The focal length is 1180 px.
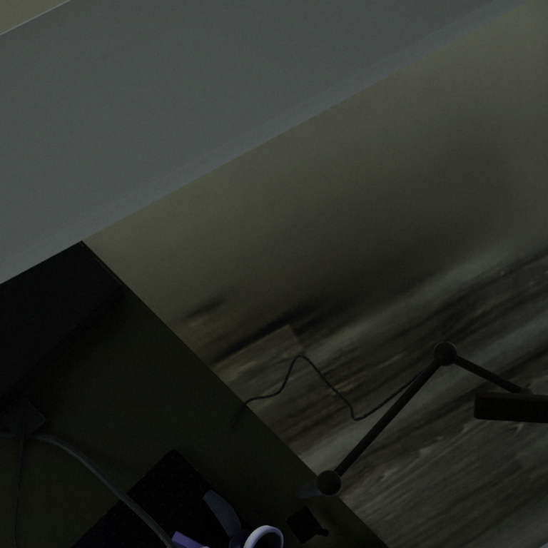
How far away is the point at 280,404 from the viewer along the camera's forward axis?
119.40 inches

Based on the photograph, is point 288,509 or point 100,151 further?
point 288,509

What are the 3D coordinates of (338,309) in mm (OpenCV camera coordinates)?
(170, 93, 3101)

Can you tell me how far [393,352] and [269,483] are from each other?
2.973 feet

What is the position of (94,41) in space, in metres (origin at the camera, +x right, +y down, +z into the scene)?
(-0.118, -0.153, 0.774)

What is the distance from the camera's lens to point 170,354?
7.562 ft

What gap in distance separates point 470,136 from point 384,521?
106.9 cm

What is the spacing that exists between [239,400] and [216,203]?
3.206 feet

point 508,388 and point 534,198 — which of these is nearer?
point 508,388

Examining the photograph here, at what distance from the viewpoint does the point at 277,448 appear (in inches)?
89.44

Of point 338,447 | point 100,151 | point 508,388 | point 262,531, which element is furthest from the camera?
point 338,447

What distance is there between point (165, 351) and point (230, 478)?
27.7cm

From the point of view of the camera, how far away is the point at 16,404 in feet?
7.333

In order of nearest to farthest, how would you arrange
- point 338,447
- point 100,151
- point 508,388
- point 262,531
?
1. point 100,151
2. point 508,388
3. point 262,531
4. point 338,447

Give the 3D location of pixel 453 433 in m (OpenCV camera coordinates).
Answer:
(0.462, 0.411, 3.032)

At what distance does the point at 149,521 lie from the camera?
2138 mm

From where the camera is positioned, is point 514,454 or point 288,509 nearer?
point 288,509

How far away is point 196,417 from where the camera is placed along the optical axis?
2.278 metres

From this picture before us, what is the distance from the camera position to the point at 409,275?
3132 millimetres

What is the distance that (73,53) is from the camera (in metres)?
0.771

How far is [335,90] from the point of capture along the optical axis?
0.786 meters

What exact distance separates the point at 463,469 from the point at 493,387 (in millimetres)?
231

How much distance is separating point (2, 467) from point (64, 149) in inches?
62.70
